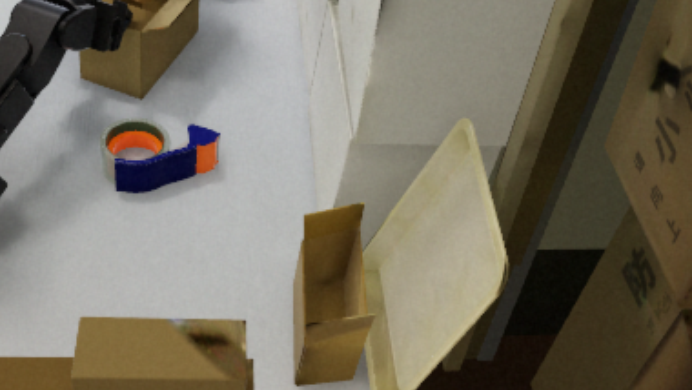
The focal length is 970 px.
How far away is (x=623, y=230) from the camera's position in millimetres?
989

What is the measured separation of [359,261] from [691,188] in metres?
0.451

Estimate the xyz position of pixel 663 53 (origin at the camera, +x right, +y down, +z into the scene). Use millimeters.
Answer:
(272, -121, 829)

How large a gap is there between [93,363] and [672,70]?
577 millimetres

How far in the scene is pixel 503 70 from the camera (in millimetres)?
1085

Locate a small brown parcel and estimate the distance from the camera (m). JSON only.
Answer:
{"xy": [150, 367], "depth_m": 0.903}

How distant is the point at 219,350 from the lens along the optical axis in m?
0.926

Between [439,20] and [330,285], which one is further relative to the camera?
[330,285]

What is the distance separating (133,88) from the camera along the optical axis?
1.432 m

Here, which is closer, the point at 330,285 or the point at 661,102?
the point at 661,102

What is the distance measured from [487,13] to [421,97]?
0.126m

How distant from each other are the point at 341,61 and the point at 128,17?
1.069 ft

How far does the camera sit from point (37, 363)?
0.975 meters

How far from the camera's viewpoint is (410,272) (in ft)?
3.826

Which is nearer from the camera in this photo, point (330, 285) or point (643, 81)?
point (643, 81)

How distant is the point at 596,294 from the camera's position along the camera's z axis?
105.0 cm

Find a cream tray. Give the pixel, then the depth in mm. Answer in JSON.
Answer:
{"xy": [407, 265], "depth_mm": 1179}

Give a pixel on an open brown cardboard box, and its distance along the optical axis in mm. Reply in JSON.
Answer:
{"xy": [321, 312], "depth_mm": 1216}

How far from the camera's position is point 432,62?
106.3 cm

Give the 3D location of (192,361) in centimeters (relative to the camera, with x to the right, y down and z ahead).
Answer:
(-14.5, 15.6, 91.3)
